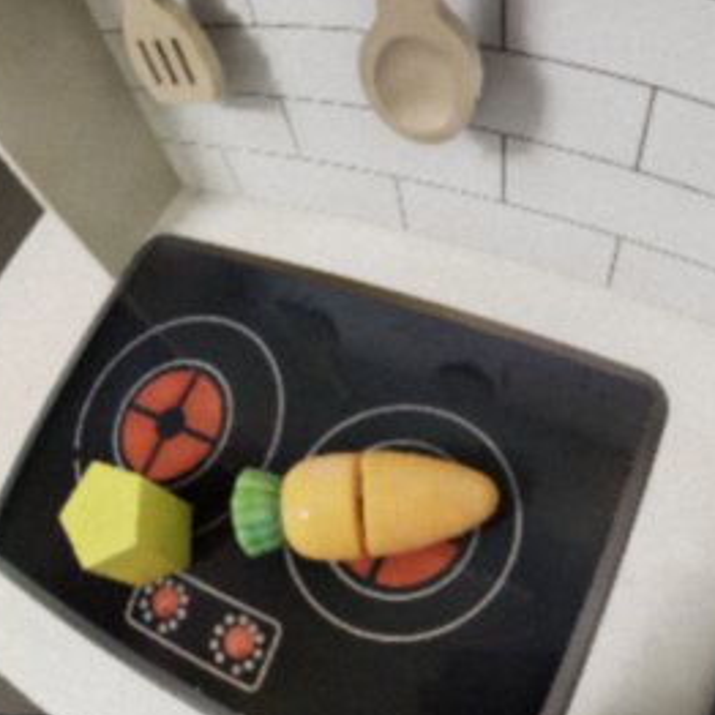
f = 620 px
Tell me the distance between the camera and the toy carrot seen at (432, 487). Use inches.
7.6 inches.
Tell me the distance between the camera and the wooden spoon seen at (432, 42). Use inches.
6.2 inches.
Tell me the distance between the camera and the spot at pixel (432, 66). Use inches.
6.7 inches.
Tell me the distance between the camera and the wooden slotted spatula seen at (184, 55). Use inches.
8.5 inches.
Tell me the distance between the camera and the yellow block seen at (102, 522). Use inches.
8.1 inches.
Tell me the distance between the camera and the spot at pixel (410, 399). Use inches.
9.6 inches.
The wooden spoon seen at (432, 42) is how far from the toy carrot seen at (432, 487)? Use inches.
5.3 inches
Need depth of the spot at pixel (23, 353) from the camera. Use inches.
Somewhere near 12.6 inches.
